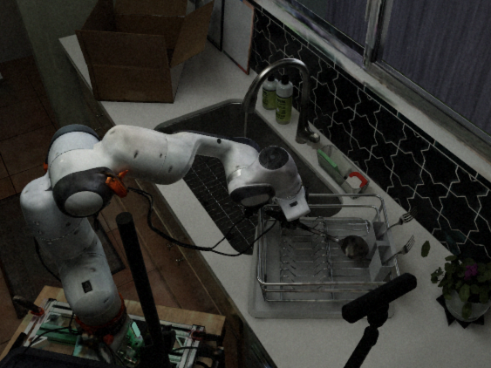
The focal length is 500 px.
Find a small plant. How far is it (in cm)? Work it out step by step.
Position in the image: (467, 290)
Opposite edges: (454, 255), (486, 310)
Span in pixels = √((486 - 454)² + (310 - 255)²) = 64 px
True span ≈ 16.3 cm
Distance = focal length · true span / span in pixels = 500 · 16.3 / 64 = 127.3 cm
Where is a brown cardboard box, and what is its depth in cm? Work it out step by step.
Position in the image: (151, 54)
Opposite edges: (76, 37), (201, 51)
Span in pixels = √((201 - 76)² + (51 - 37)²) = 126 px
True span ≈ 44.1 cm
Distance = focal length · true span / span in pixels = 500 · 44.1 / 126 = 175.0 cm
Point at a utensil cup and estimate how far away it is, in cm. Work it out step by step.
Position in the image: (380, 255)
Opposite edges: (375, 221), (385, 276)
Span in pixels = √((385 - 375)² + (276 - 221)²) = 56 px
True span ≈ 16.4 cm
Distance = focal length · true span / span in pixels = 500 · 16.4 / 56 = 146.4 cm
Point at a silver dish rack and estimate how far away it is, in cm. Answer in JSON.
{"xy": [260, 279], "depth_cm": 130.4}
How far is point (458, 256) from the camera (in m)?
1.36
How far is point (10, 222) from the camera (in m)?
2.67
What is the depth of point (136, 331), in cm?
142.7
